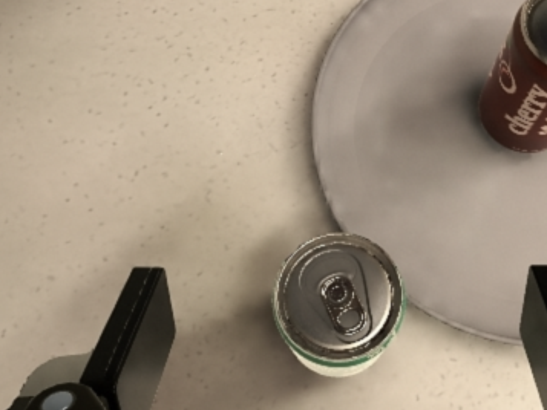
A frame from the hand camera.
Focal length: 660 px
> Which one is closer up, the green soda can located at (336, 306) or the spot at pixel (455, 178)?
the green soda can located at (336, 306)
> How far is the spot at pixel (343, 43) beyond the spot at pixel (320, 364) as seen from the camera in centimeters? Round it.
14 centimetres
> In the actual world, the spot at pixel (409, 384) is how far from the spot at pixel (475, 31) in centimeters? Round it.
23 centimetres
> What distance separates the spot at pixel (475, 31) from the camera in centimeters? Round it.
42 centimetres
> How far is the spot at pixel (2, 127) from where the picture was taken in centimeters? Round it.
43 centimetres
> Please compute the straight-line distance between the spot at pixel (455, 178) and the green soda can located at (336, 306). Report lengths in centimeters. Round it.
15 centimetres
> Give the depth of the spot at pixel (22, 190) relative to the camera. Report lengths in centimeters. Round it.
42 centimetres
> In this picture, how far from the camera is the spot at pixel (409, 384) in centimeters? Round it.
36 centimetres
